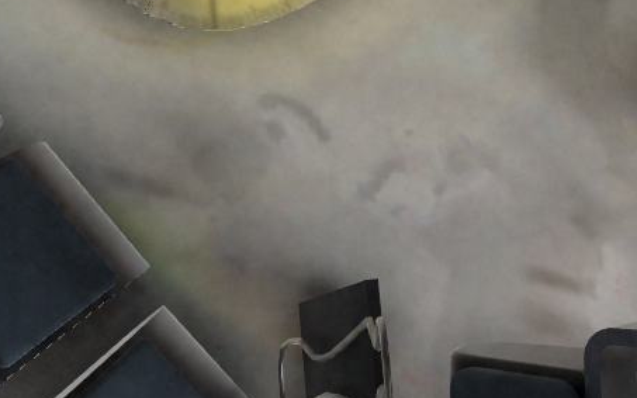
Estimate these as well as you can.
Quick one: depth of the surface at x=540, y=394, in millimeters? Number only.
77
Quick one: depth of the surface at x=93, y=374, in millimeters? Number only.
87
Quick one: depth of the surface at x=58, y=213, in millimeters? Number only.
92
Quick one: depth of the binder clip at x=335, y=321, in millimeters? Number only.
107
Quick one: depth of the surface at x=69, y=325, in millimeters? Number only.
90
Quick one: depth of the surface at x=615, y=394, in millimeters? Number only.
76
